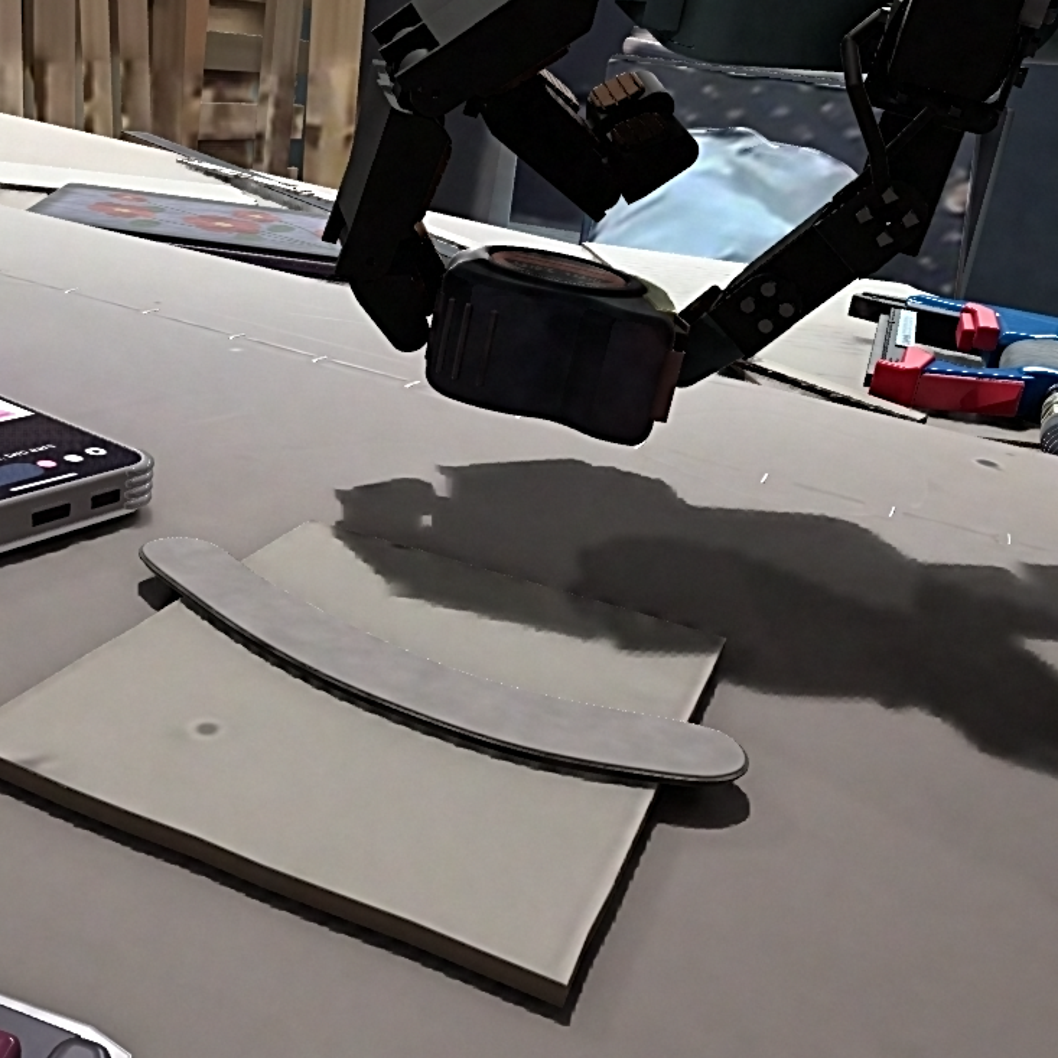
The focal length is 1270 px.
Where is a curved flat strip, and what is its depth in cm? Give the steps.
Position in the image: (233, 602)
Endpoints: (154, 574), (723, 785)
Apparent span = √((723 - 154)² + (785 - 574)²) = 607 px
Actual span ≈ 12.8 cm
Distance from the camera = focal length · actual span / apparent span = 1270 · 12.8 / 607 = 26.8 cm
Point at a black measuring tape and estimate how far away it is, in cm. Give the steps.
Position in the image: (606, 384)
Endpoints: (434, 307), (679, 372)
Apparent span = √((679 - 434)² + (372 - 307)²) = 253 px
Actual span ≈ 6.6 cm
Distance from the camera = focal length · actual span / apparent span = 1270 · 6.6 / 253 = 33.1 cm
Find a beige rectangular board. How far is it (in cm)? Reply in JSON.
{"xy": [214, 783], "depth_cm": 21.5}
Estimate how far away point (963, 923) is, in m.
0.216
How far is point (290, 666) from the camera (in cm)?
25.4
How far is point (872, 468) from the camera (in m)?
0.466
